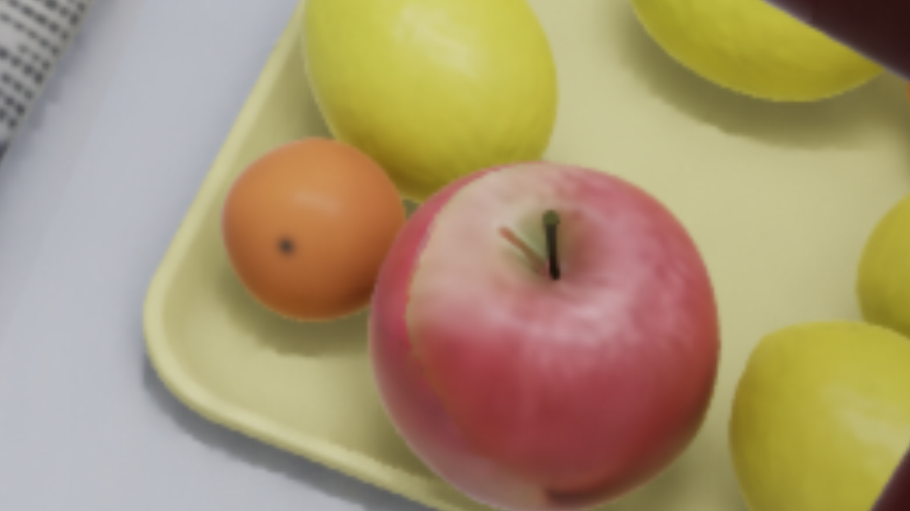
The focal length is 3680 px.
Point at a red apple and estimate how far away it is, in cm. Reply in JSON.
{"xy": [544, 320], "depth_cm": 83.5}
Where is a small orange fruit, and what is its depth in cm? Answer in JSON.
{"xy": [306, 260], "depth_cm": 88.6}
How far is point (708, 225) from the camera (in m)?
0.936
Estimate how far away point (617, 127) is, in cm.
95.5
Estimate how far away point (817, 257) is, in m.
0.930
